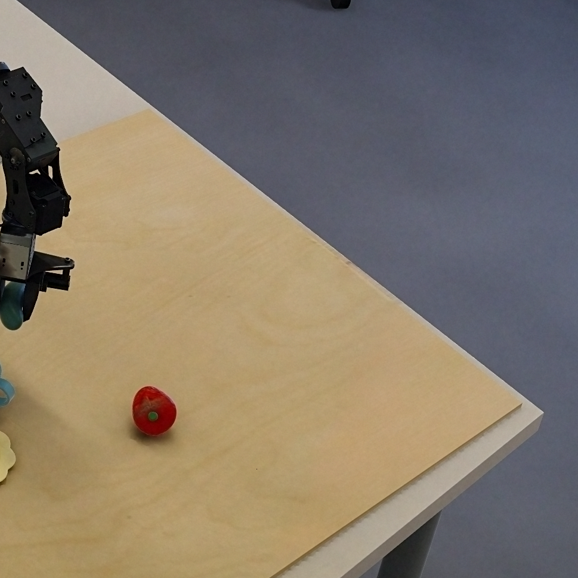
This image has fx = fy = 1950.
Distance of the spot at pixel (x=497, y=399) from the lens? 6.3 ft
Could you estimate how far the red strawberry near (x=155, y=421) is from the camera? 5.8 ft
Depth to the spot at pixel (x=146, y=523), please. 5.5 ft
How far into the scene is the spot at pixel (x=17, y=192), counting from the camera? 5.5 ft
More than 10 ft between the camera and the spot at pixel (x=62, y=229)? no
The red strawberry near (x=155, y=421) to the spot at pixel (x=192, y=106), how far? 6.6 ft
